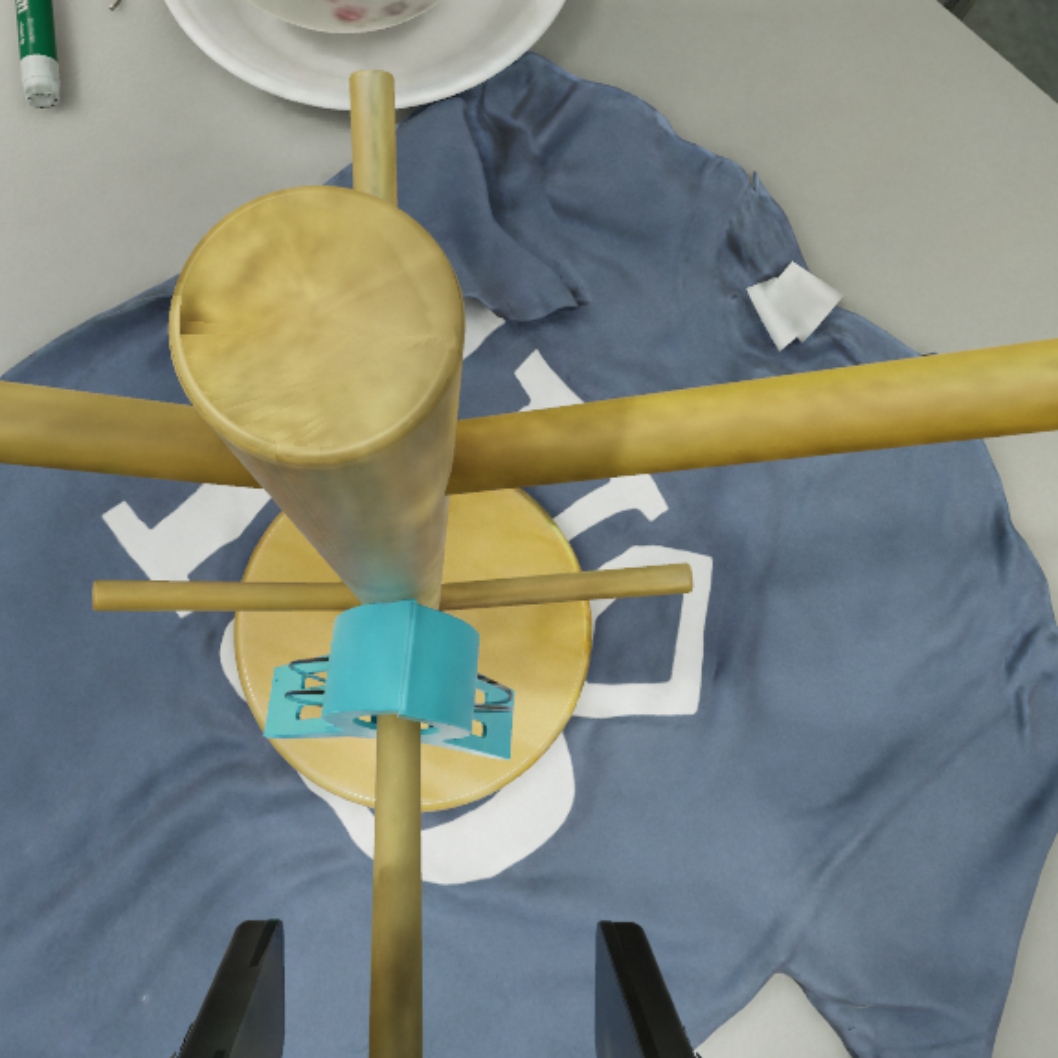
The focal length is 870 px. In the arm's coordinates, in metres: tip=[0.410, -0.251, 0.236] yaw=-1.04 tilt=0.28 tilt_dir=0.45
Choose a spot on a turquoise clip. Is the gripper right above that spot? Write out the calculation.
Turquoise clip: pixel (381, 660)
Going straight down, the gripper lands at: (437, 789)
Gap right in the image ≈ -0.012 m
Gap up in the image ≈ 0.049 m
Image right, in the arm's axes = (cos(yaw), sin(yaw)) = (cos(-1.04), sin(-1.04)) = (0.506, -0.862)
Image up, in the arm's axes = (-sin(yaw), cos(yaw)) = (0.862, 0.506)
Move = gap right · image right + gap up · image up = -0.012 · (0.506, -0.862) + 0.049 · (0.862, 0.506) = (0.036, 0.035) m
Target = tip + move = (0.410, -0.251) + (0.036, 0.035) = (0.446, -0.216) m
Length of the move = √(0.036² + 0.035²) = 0.050 m
Lined up (within 0.02 m)? 0.050 ≥ 0.02, so no
